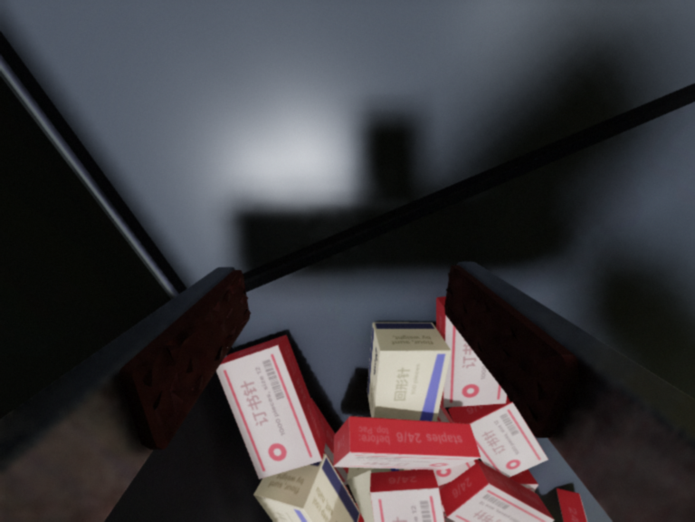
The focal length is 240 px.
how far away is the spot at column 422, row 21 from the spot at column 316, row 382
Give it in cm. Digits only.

19.2

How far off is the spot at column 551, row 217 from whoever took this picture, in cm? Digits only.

12.7

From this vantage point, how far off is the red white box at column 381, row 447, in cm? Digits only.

11.5

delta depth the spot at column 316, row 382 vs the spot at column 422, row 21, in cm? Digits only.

5.9

